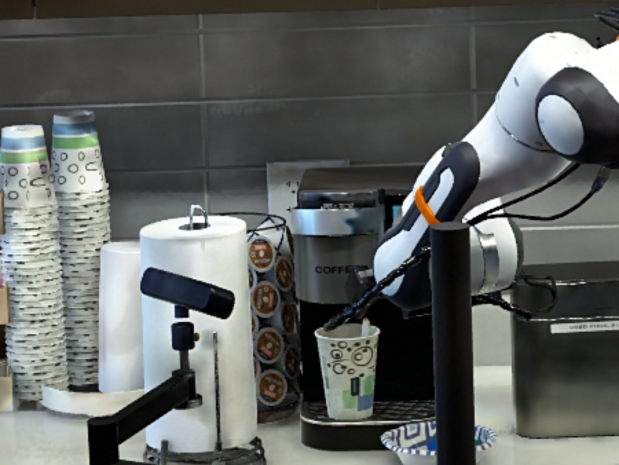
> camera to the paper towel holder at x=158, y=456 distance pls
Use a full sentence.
Along the camera's viewing axis, the paper towel holder at x=158, y=456 is 3.50 meters out.
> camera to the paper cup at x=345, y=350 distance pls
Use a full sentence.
Along the camera's viewing axis, the paper cup at x=345, y=350 is 3.56 meters out.
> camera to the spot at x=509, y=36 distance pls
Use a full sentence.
Along the camera's viewing axis, the spot at x=509, y=36 is 3.95 meters out.
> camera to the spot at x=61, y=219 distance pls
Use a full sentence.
Along the camera's viewing axis, the spot at x=61, y=219 is 3.90 meters out.
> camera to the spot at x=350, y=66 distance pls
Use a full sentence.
Along the camera's viewing axis, the spot at x=350, y=66 is 3.97 meters out.
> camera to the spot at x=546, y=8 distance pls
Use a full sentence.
Along the camera's viewing axis, the spot at x=546, y=8 is 3.94 meters out.
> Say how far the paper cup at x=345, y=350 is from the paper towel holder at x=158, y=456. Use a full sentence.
As the crow flies, the paper cup at x=345, y=350 to the paper towel holder at x=158, y=456 is 0.29 meters.
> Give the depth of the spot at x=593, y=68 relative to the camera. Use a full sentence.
Seen from the camera, the spot at x=593, y=68 lies at a depth of 2.85 meters.
